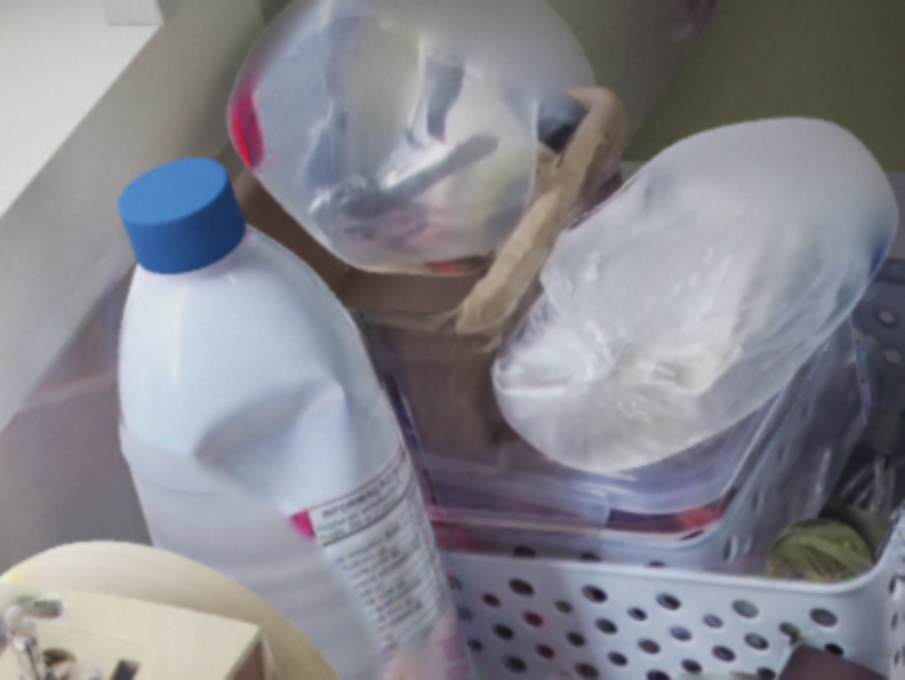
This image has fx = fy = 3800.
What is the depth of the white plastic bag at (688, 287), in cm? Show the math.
Real size ≈ 8.5 cm
Endpoints: (614, 193), (773, 395)
Apparent size = √((773 - 614)² + (395 - 193)²) = 257 px
Distance = focal length × real size / apparent size = 3800 × 8.5 / 257 = 125.7 cm
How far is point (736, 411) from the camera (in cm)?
117.8
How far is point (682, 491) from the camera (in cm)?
121.1
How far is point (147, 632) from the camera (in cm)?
89.5
